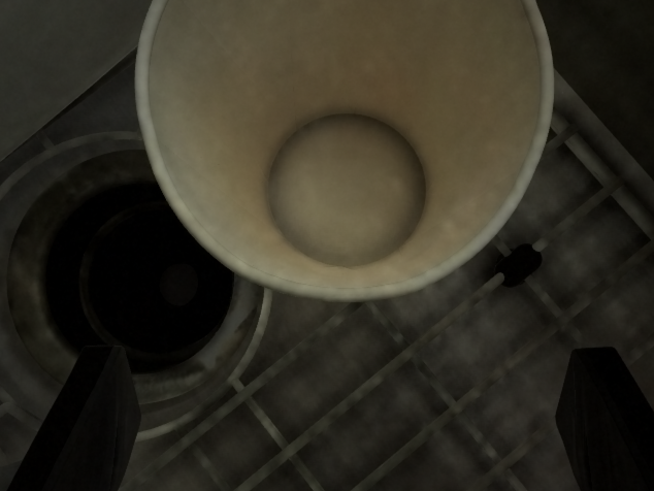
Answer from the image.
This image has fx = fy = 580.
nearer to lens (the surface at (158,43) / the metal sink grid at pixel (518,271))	the surface at (158,43)
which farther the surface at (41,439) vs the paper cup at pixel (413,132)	the paper cup at pixel (413,132)
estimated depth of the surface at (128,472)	0.248 m
